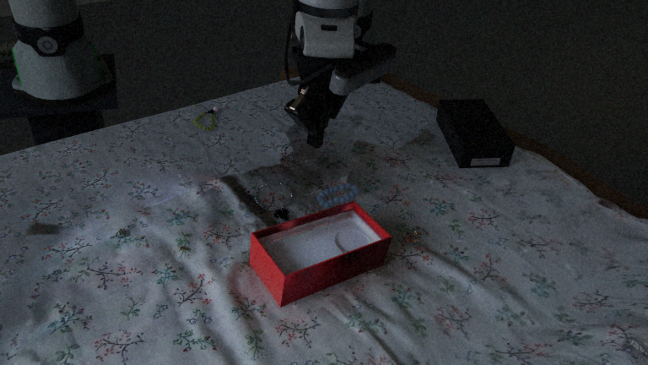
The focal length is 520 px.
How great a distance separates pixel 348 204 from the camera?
79.9 cm

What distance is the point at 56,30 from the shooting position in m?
0.947

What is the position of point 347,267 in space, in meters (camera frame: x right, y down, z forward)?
(0.033, 0.119, 0.725)

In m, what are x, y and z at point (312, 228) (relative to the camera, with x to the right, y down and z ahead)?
(-0.017, 0.069, 0.771)

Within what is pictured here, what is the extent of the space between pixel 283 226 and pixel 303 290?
9.8cm

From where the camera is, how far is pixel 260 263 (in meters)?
0.711

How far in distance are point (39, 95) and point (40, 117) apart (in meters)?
0.074

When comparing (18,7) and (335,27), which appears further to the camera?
(18,7)

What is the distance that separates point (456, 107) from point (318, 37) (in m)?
0.524

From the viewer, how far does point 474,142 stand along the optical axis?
0.970m

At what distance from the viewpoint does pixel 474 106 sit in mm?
1086

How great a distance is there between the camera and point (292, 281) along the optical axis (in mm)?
669

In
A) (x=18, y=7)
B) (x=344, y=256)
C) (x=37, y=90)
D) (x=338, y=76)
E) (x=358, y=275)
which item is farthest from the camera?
(x=37, y=90)

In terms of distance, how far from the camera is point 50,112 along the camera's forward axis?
3.336 ft

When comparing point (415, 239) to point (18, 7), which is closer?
point (415, 239)

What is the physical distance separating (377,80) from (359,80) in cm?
59.1

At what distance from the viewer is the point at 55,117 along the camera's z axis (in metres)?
1.079
